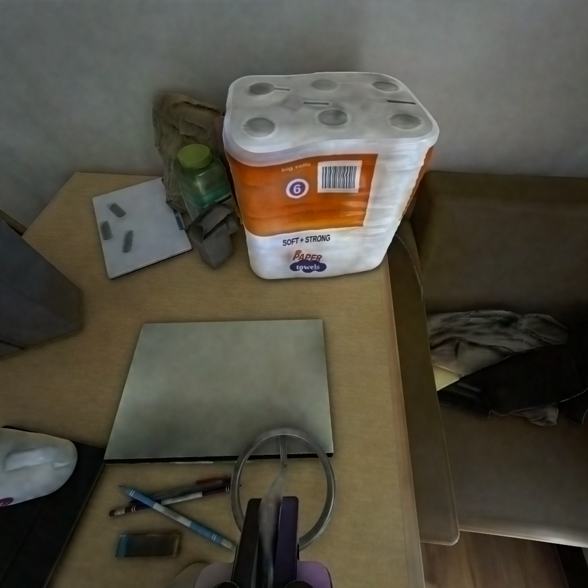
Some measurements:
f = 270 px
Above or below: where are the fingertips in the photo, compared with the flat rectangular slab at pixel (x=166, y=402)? below
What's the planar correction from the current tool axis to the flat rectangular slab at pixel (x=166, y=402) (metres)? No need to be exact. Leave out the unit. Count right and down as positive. -0.20, 0.08
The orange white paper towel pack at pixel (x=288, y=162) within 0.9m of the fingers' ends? yep
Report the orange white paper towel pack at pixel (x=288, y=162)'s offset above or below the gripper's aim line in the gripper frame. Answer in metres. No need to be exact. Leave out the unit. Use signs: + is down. -0.28
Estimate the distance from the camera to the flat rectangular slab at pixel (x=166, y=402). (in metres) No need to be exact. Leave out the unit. 0.44
